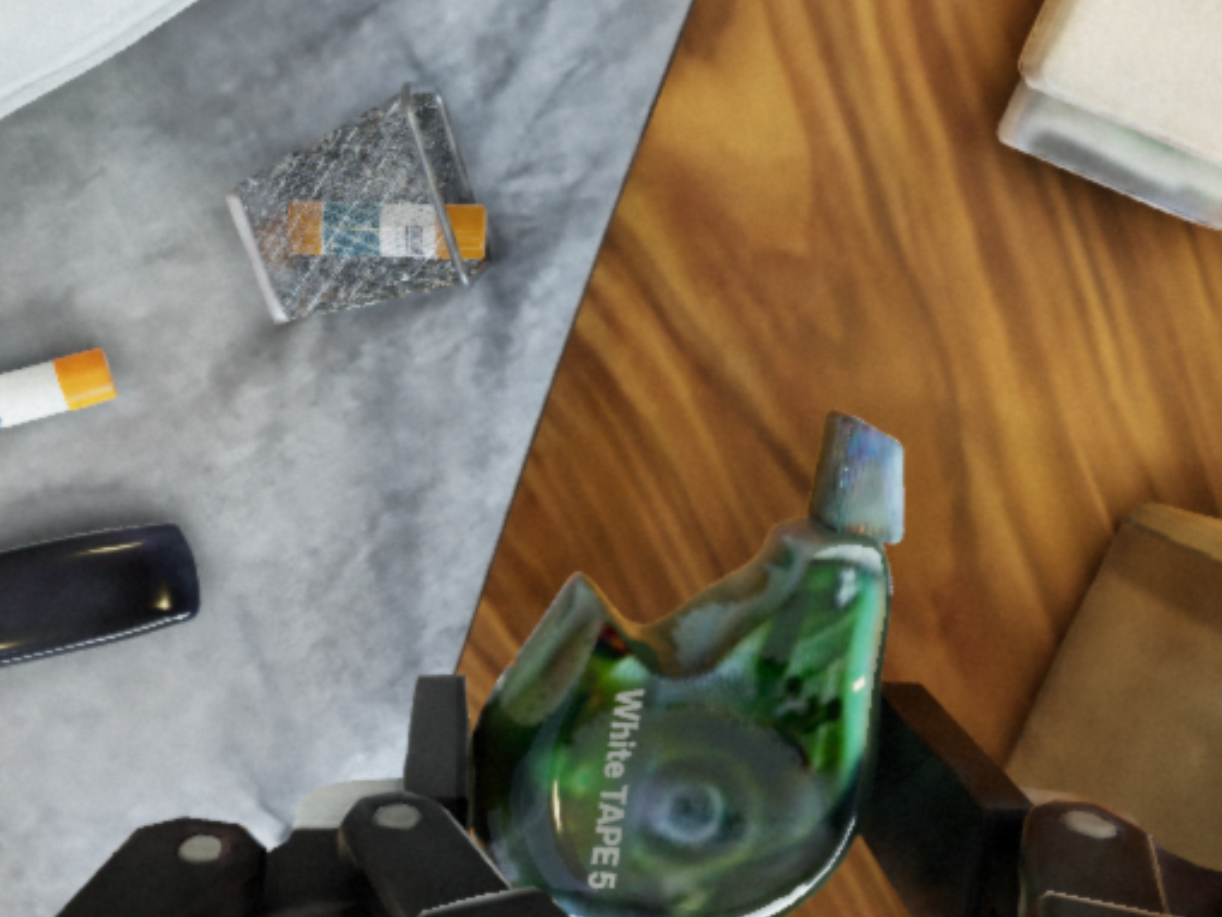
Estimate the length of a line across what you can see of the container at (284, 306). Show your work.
Actual span ~ 9.1 cm
Edge pixels: (330, 132), (381, 299)
Span in pixels = sqrt((381 - 330)**2 + (299 - 132)**2) = 175 px
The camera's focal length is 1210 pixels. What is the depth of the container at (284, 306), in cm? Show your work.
Distance from the camera = focal length * actual span / span in pixels = 1210 * 9.1 / 175 = 62.9 cm
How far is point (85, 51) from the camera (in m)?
0.492
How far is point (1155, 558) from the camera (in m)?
0.198
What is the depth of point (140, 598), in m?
0.666
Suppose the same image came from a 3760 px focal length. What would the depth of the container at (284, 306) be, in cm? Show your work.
Distance from the camera = focal length * actual span / span in pixels = 3760 * 9.1 / 175 = 195.5 cm
